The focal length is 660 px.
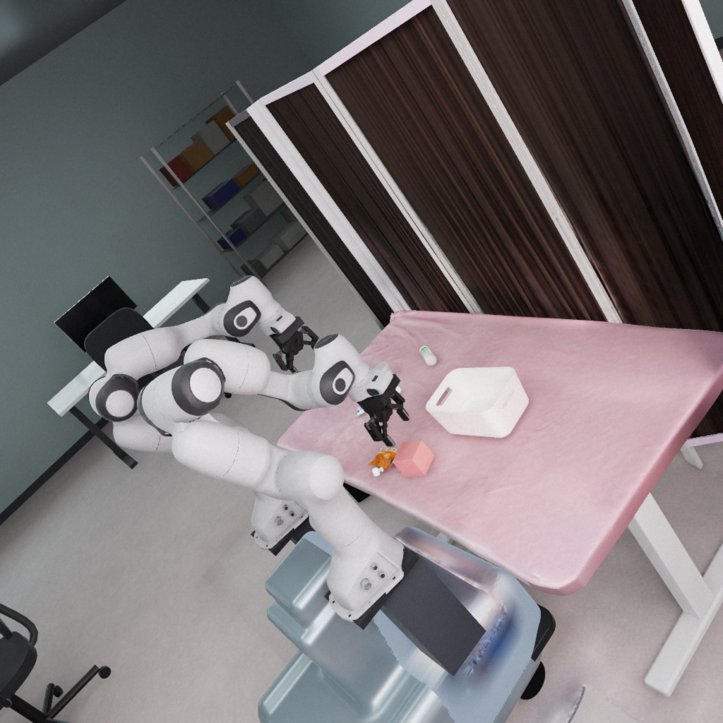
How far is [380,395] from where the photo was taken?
1630mm

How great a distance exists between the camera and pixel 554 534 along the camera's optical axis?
1.384m

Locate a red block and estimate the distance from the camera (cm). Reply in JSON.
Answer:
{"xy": [416, 460], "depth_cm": 177.8}

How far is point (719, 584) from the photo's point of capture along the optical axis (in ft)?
6.023

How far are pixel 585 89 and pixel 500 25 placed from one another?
0.245m

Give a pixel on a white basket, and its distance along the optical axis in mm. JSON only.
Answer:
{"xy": [489, 389], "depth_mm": 1857}

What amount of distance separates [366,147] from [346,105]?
13.4cm

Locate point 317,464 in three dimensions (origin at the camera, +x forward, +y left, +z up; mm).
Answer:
(1384, 92, -214)

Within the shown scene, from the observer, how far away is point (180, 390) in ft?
4.059

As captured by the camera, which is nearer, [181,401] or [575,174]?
[181,401]

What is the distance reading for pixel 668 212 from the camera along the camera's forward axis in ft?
5.472

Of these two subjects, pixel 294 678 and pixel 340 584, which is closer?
pixel 340 584

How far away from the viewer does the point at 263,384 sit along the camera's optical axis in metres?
1.438

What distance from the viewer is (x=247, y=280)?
1.869 m

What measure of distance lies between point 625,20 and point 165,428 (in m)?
1.293

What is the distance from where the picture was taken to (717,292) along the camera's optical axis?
176.4cm

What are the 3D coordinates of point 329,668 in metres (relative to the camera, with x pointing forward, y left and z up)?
(1.703, 0.082, -0.786)

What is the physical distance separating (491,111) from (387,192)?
1.720 ft

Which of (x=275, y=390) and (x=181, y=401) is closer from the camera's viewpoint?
(x=181, y=401)
